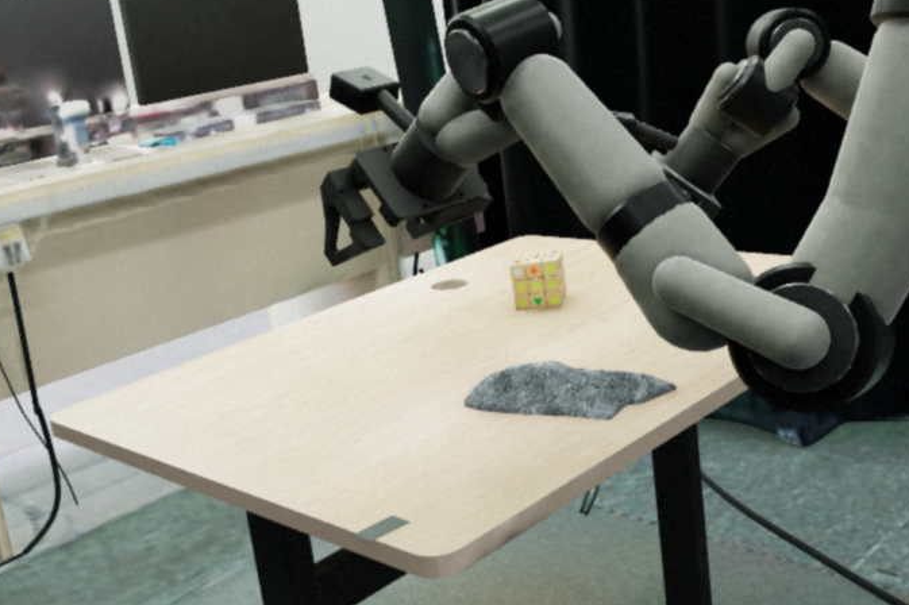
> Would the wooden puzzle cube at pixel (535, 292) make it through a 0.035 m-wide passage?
no
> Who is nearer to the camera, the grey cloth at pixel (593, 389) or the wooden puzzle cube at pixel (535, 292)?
the grey cloth
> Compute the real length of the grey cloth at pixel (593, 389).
0.17 m
